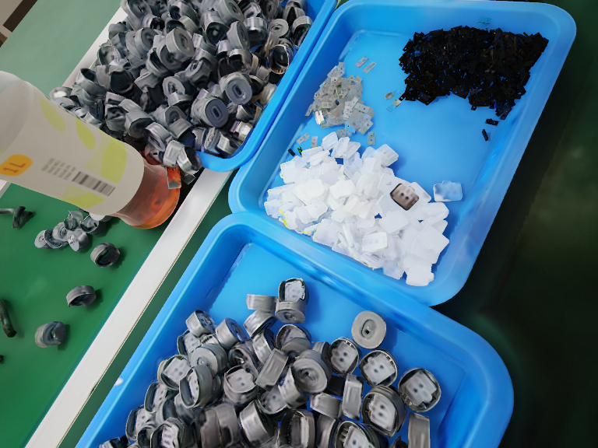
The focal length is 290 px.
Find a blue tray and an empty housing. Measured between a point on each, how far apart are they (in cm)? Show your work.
Blue tray: at (365, 26), depth ≈ 33.1 cm
Empty housing: at (107, 256), depth ≈ 36.1 cm
Difference in the image plane ≈ 41.3 cm
Depth difference = 36.1 - 33.1 = 3.0 cm
Distance = sqrt(difference in the image plane^2 + depth difference^2) = sqrt(41.3^2 + 3.0^2) = 41.4 cm
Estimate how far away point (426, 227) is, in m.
0.232
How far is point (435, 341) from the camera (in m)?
0.206
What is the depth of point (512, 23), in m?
0.258
